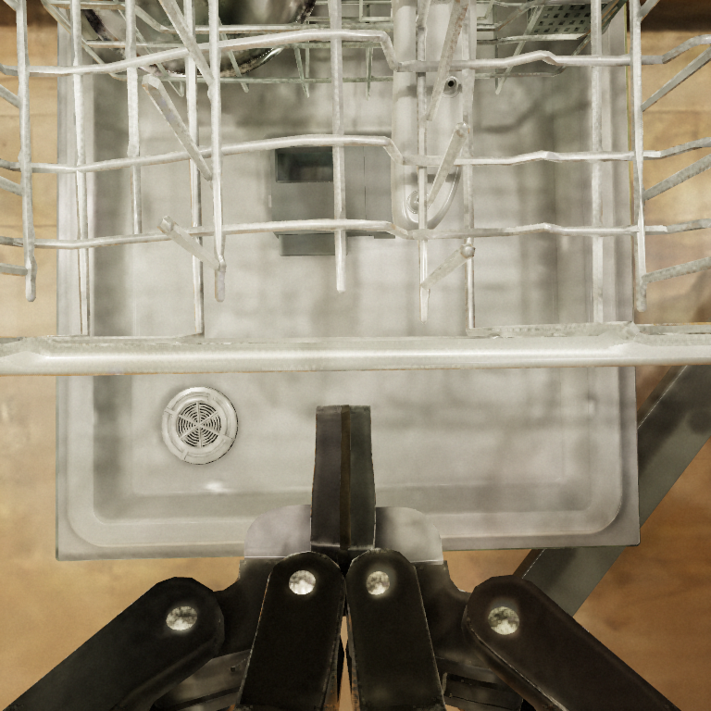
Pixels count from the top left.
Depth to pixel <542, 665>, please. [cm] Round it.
around 9 centimetres
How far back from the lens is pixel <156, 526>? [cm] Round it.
around 62 centimetres
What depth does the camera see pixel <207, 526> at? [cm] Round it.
around 62 centimetres
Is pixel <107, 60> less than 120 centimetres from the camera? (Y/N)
Y
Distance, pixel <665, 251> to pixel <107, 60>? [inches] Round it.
around 29 inches
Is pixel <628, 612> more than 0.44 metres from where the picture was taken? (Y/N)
Y
